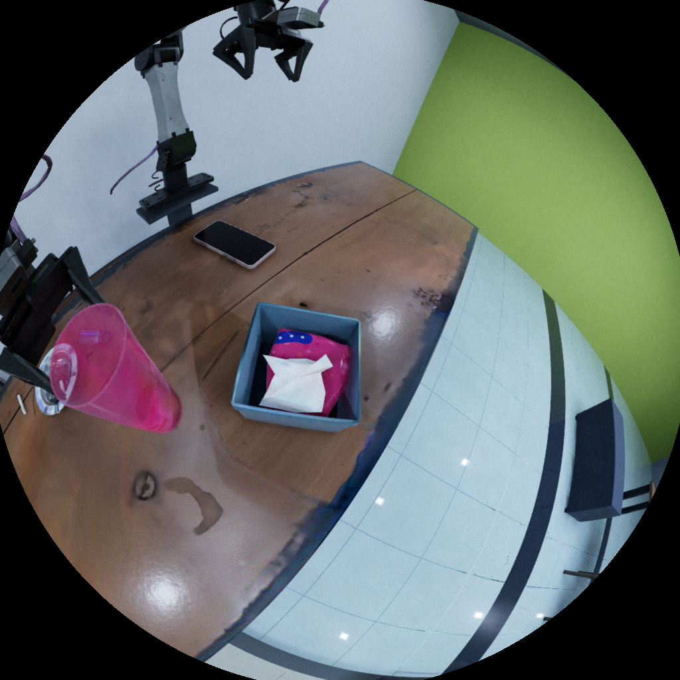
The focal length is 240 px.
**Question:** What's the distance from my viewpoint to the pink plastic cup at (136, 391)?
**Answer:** By my estimate, the pink plastic cup at (136, 391) is 136 mm from the camera.

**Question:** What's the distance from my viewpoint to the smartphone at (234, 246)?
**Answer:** By my estimate, the smartphone at (234, 246) is 387 mm from the camera.

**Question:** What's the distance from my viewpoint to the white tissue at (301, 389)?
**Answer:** By my estimate, the white tissue at (301, 389) is 227 mm from the camera.

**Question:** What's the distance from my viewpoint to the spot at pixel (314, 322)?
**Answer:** By my estimate, the spot at pixel (314, 322) is 277 mm from the camera.

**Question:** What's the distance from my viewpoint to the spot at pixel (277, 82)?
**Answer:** By my estimate, the spot at pixel (277, 82) is 673 mm from the camera.

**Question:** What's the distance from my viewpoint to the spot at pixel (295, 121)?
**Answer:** By my estimate, the spot at pixel (295, 121) is 994 mm from the camera.

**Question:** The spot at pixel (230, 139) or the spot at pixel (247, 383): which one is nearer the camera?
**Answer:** The nearer to the camera, of the spot at pixel (230, 139) and the spot at pixel (247, 383), is the spot at pixel (247, 383).

